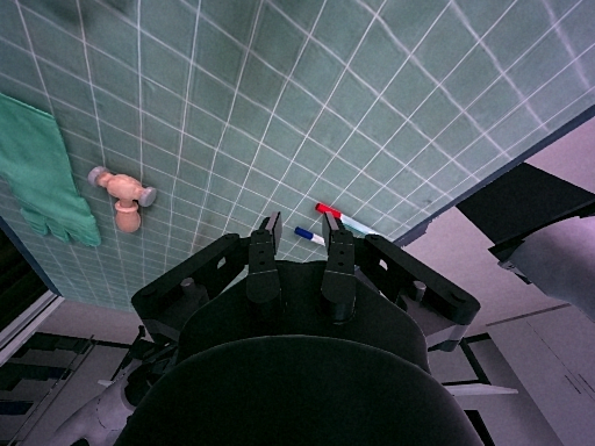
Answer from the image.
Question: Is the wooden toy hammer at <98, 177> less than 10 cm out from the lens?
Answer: no

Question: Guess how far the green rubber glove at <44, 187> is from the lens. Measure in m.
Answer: 0.278 m

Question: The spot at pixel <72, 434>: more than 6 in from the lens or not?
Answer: yes

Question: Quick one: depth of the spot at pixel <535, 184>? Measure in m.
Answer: 0.345 m

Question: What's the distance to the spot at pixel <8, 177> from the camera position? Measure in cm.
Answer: 26.8 cm

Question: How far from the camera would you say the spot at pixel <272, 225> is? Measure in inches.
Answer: 5.0 in

